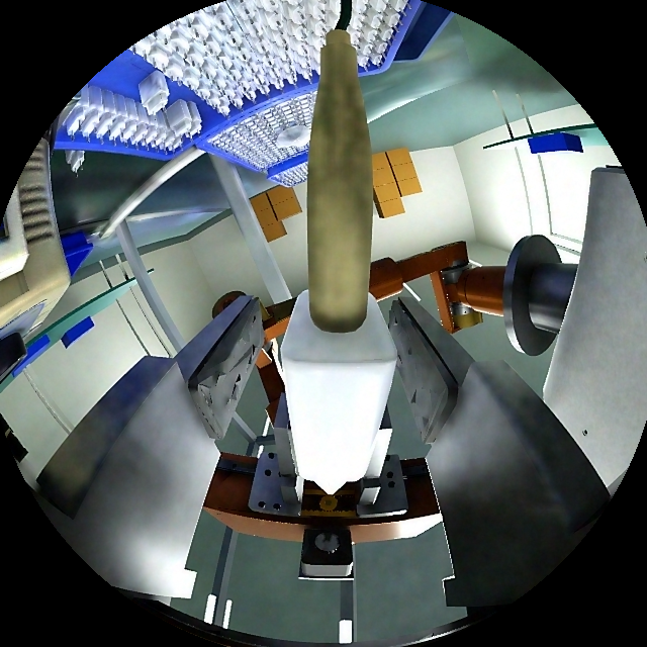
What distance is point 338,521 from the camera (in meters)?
0.096

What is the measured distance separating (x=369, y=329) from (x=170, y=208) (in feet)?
3.834

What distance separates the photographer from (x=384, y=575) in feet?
2.843

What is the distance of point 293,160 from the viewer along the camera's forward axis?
0.839 meters

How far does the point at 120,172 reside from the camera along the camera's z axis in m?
0.328

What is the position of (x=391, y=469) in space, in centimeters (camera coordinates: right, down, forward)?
(3.9, 8.4, 11.2)

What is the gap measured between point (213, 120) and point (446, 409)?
0.534 m

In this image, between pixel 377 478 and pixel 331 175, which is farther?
pixel 377 478

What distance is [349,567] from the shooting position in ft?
0.211

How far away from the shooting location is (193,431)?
0.032m

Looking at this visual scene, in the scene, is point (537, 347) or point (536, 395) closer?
point (536, 395)

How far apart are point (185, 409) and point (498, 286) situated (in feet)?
1.193

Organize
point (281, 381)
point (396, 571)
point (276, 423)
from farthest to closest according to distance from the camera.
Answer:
point (396, 571) > point (281, 381) > point (276, 423)

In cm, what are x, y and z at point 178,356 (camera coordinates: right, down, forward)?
(-2.8, 0.6, 3.8)

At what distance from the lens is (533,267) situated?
200 millimetres

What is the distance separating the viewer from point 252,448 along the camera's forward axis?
988 mm

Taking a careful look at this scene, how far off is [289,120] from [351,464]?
24.95 inches
